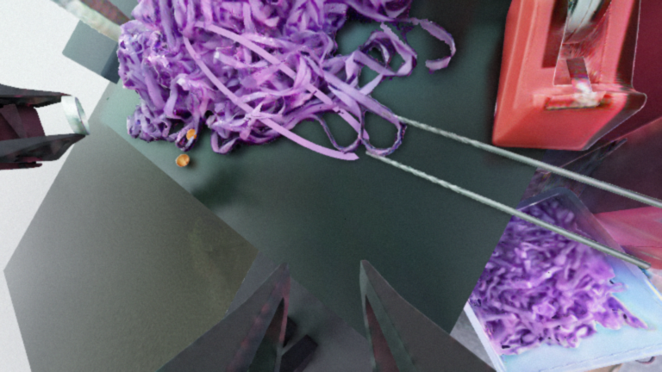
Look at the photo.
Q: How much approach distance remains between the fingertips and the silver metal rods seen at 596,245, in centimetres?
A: approx. 4.6 centimetres
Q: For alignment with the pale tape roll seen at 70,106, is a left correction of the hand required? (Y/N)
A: Y
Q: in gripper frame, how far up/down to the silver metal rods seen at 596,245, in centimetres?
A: down 2.5 centimetres
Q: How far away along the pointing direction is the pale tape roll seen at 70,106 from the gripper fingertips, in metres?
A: approx. 0.191 metres
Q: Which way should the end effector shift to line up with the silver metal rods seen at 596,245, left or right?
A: right
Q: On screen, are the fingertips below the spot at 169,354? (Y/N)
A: N
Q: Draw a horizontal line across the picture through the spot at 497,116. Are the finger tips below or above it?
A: below
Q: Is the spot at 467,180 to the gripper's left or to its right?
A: right
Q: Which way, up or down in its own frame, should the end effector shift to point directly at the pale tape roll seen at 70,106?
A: up
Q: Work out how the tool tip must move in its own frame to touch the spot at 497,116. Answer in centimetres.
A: right 15.7 centimetres, up 5.9 centimetres, forward 12.2 centimetres
